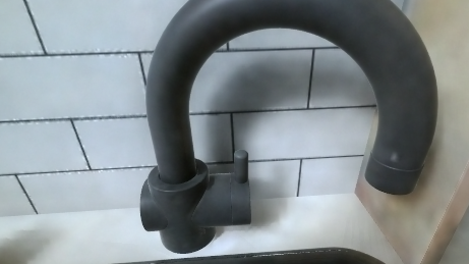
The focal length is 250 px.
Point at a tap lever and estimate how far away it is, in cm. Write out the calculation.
Position in the image: (237, 183)
Edge pixels: (238, 150), (242, 225)
Apparent size = √((242 − 238)² + (225 − 150)²) = 75 px
Physical size ≈ 4.5 cm
Depth = focal length × physical size / apparent size = 250 × 4.5 / 75 = 15.0 cm
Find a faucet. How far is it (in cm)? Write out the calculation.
Position in the image: (176, 214)
Edge pixels: (140, 208), (230, 203)
Apparent size = √((230 − 140)² + (208 − 203)²) = 90 px
Physical size ≈ 5.0 cm
Depth = focal length × physical size / apparent size = 250 × 5.0 / 90 = 13.9 cm
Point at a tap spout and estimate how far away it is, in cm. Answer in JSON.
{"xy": [412, 97], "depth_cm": 8.8}
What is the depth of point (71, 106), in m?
0.151
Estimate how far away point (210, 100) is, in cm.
15.6
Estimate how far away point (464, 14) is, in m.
0.102
